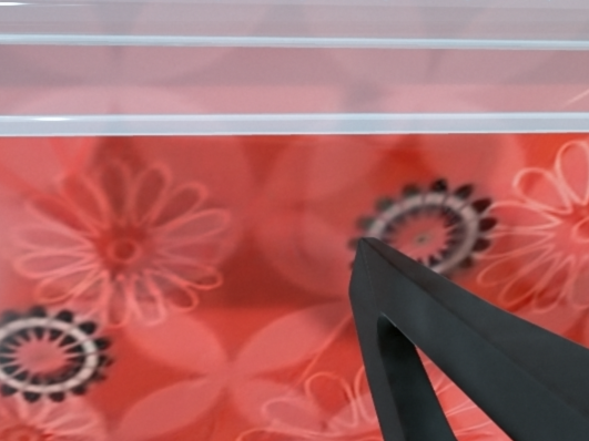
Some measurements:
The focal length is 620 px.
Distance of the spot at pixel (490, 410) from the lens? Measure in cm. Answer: 8.2
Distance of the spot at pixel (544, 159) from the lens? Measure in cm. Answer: 22.5
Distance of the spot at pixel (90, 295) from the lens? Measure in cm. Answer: 22.3
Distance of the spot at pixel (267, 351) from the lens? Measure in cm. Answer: 26.0
